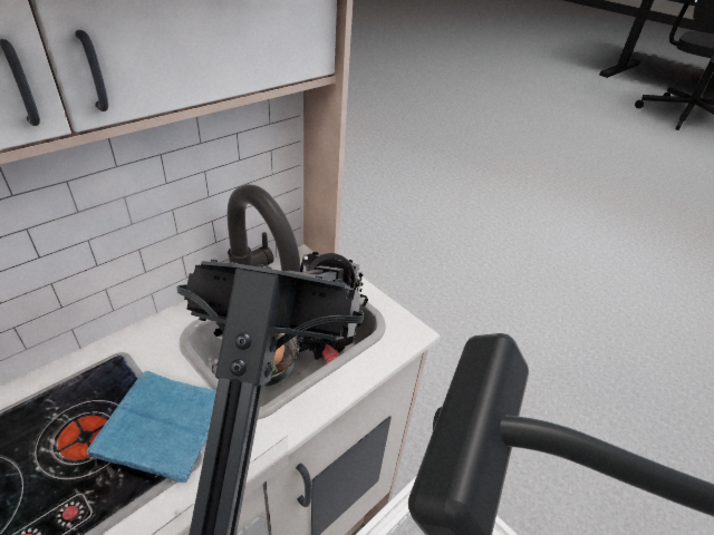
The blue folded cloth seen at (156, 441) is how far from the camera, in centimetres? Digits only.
50.2
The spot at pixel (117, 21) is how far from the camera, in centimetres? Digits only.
39.2
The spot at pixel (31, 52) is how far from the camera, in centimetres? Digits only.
36.3
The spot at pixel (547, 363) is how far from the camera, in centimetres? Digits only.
152.5
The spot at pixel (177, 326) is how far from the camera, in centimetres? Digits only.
64.2
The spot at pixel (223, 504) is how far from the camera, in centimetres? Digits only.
24.8
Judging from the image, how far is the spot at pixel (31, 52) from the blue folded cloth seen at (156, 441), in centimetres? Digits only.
37.3
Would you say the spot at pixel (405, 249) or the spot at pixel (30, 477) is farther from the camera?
spot at pixel (405, 249)
